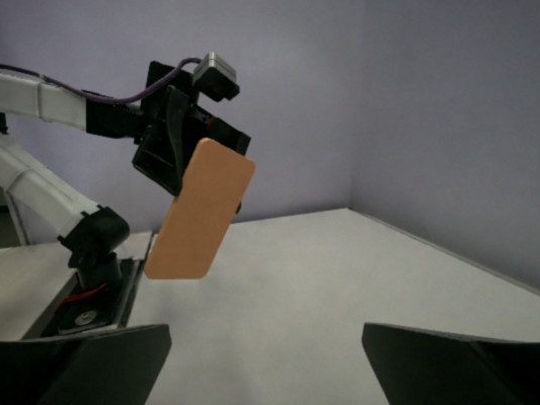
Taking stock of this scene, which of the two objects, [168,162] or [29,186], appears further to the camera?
[29,186]

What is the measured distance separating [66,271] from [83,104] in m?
0.388

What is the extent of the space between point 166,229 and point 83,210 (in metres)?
0.258

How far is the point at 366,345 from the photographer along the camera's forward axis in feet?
0.335

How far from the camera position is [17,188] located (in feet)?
1.164

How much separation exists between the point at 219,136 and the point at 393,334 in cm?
29.5

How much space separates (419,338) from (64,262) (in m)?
0.714

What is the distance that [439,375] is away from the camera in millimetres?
61

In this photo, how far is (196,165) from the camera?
0.226 meters

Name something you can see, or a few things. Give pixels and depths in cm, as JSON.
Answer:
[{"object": "flat rounded slab", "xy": [207, 219], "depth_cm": 25.9}]

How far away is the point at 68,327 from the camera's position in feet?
1.128

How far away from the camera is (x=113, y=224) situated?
40.7 centimetres

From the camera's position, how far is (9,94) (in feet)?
1.041

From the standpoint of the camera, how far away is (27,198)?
1.182 feet

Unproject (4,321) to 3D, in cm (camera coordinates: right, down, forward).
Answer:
(-42.9, 19.2, 36.6)

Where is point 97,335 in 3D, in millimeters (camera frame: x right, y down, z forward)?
(-49, 37, 64)

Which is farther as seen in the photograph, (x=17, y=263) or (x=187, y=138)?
(x=17, y=263)

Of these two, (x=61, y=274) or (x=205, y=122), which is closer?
(x=205, y=122)
